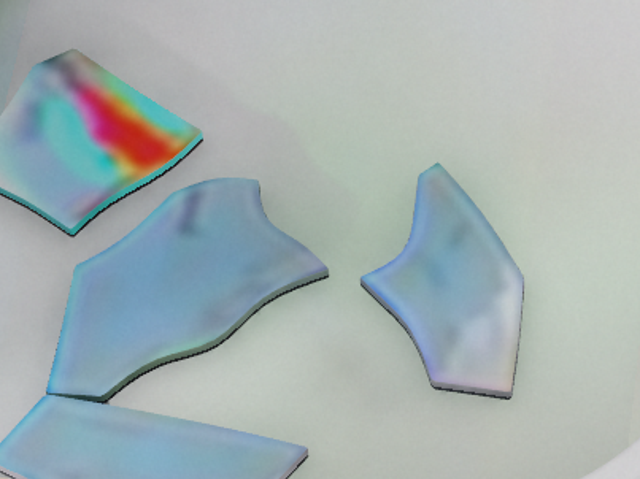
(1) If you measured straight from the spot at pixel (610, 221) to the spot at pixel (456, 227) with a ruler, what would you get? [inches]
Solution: 1.2 inches
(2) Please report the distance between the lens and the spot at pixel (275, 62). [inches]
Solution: 23.1 inches
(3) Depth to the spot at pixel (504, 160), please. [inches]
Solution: 22.5 inches
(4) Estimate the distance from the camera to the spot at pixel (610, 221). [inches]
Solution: 22.2 inches
